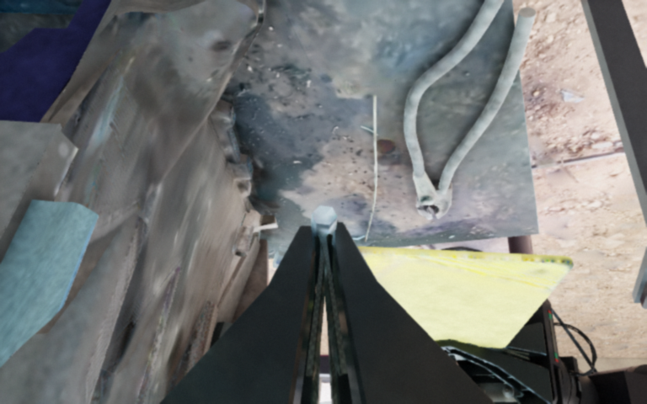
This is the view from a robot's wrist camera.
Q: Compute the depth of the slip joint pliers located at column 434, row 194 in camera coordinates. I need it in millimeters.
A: About 407 millimeters
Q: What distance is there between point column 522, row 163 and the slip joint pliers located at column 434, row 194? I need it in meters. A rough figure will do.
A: About 0.08 meters
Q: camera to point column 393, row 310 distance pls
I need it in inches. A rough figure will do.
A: About 3 inches
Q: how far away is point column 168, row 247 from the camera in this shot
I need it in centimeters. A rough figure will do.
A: About 32 centimeters
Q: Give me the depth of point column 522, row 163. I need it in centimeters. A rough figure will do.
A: About 37 centimeters
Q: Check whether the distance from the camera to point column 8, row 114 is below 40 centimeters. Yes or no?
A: Yes
